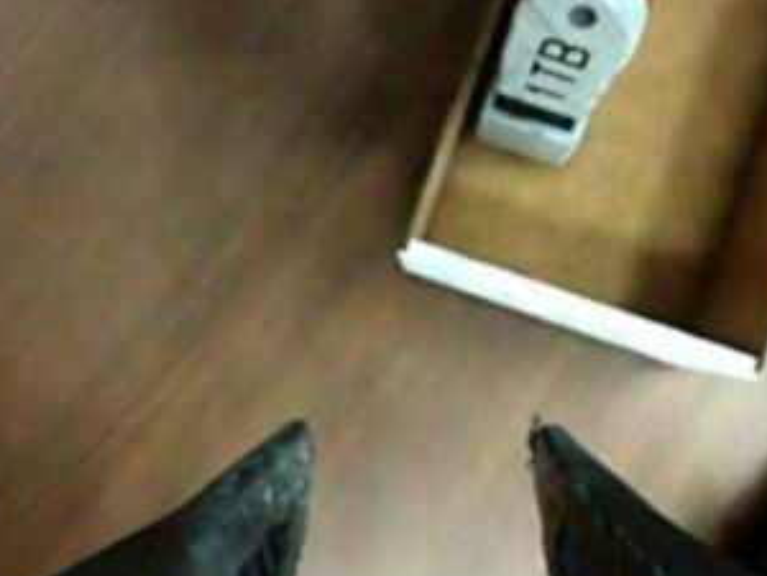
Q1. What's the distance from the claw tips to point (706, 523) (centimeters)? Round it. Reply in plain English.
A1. approx 24cm

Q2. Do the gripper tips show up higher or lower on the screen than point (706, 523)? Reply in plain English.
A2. The gripper tips are higher in the picture.

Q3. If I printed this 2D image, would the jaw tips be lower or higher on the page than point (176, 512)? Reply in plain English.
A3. In the 2D image, the jaw tips appear higher than point (176, 512).

